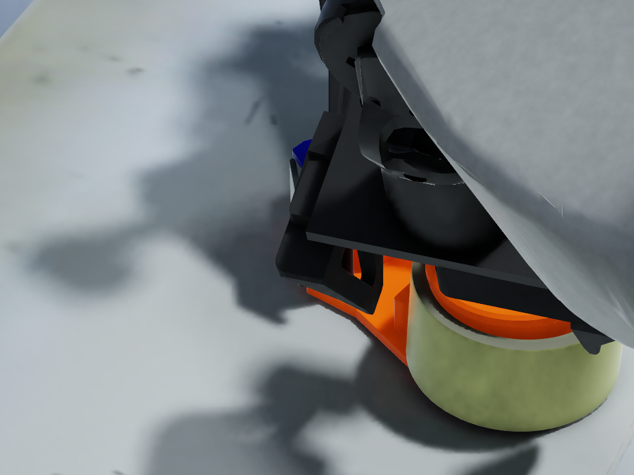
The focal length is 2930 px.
Q: What distance is pixel (585,332) from the camera at?
A: 107.9cm.
Q: Could you figure out which of pixel (476,320) and pixel (572,132) is farther away?
A: Pixel (476,320).
Q: How far into the scene is the pale yellow tape roll at (467,369), counting from the camera?
A: 117.3cm.
Q: Tell me how far it is between the pale yellow tape roll at (467,369) and pixel (585,332).
A: 10.3cm.
